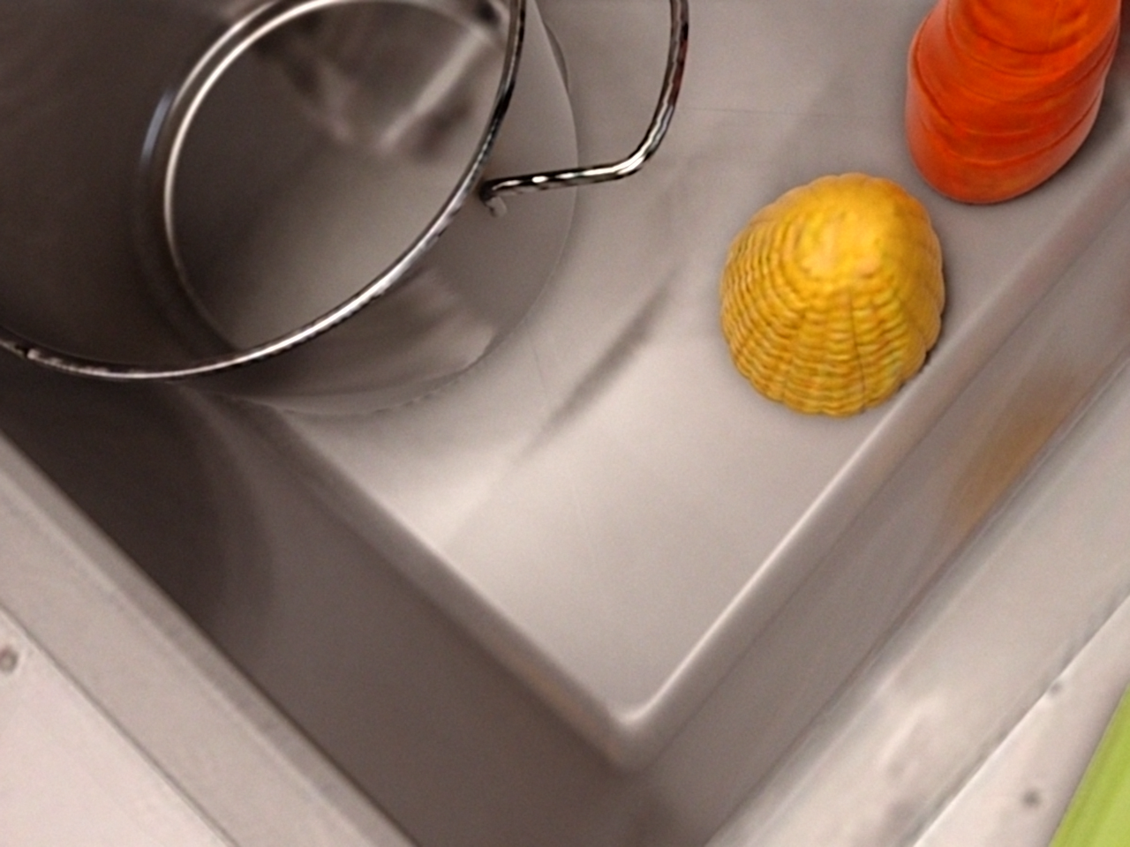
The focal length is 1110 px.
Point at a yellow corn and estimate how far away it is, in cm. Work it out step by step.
Location: (820, 268)
Opposite edges: (721, 304), (943, 288)
Span in the image = sqrt((943 - 721)**2 + (304 - 288)**2) = 223 px
Actual span ~ 3.4 cm
Distance = focal length * actual span / span in the image = 1110 * 3.4 / 223 = 16.9 cm
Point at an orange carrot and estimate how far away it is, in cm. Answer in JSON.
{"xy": [969, 120], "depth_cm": 15.9}
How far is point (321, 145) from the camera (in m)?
0.206
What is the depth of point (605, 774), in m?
0.175
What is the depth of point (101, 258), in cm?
19.3
